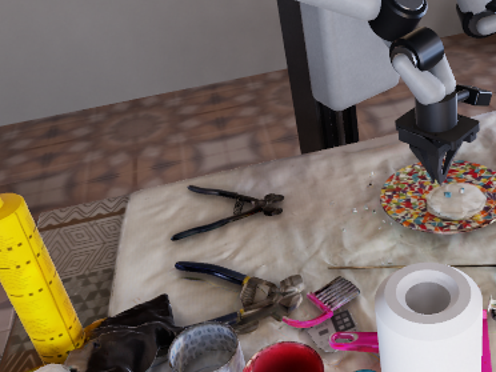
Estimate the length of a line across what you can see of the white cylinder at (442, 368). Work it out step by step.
Actual span ≈ 9.3 cm
Endpoints: (381, 368), (481, 368)
Apparent span = 481 - 381 = 100 px
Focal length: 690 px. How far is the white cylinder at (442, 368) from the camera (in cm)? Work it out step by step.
Depth = focal length · actual span / apparent span = 690 · 9.3 / 100 = 64.2 cm
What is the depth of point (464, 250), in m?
0.998
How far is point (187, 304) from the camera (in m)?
0.966
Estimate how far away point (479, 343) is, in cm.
62.2
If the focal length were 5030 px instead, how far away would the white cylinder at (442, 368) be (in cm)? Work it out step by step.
Depth = focal length · actual span / apparent span = 5030 · 9.3 / 100 = 467.8 cm
